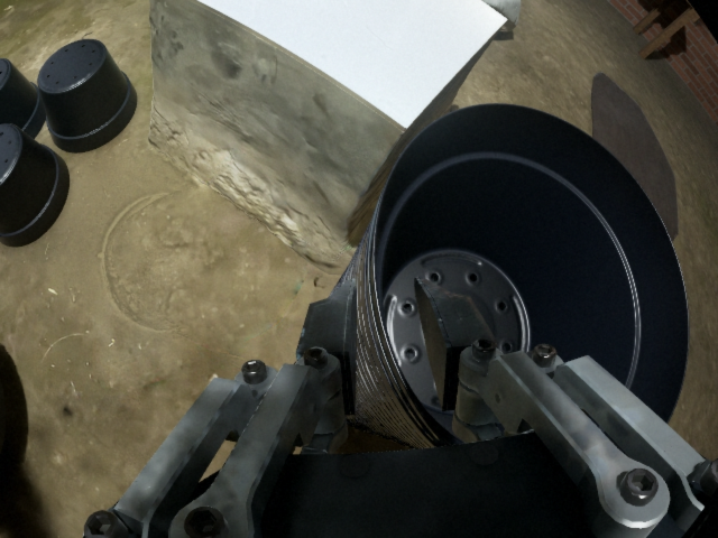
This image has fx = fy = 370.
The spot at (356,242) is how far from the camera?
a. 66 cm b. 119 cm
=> a
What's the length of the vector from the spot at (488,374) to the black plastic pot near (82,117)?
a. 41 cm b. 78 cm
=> b
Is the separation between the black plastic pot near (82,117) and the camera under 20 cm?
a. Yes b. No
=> b
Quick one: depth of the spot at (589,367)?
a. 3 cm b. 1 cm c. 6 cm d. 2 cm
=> c
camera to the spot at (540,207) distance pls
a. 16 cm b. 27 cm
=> b
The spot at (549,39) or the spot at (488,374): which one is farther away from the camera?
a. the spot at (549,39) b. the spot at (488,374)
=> a
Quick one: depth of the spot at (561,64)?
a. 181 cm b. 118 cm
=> b
